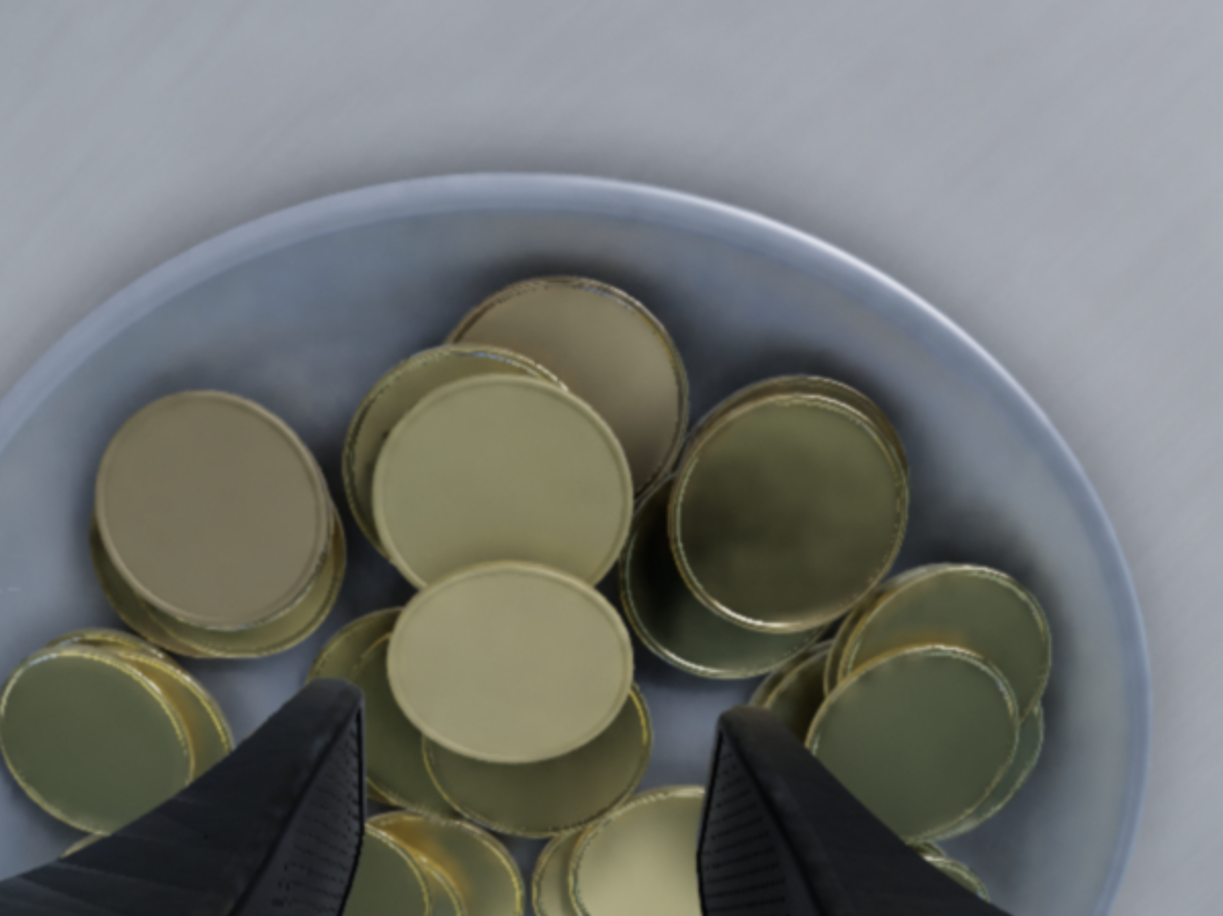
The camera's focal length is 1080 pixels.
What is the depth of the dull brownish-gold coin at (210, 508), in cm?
15.1
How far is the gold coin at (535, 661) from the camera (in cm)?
14.5
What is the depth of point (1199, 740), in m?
0.165
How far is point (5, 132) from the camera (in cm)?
14.1
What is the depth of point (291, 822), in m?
0.089
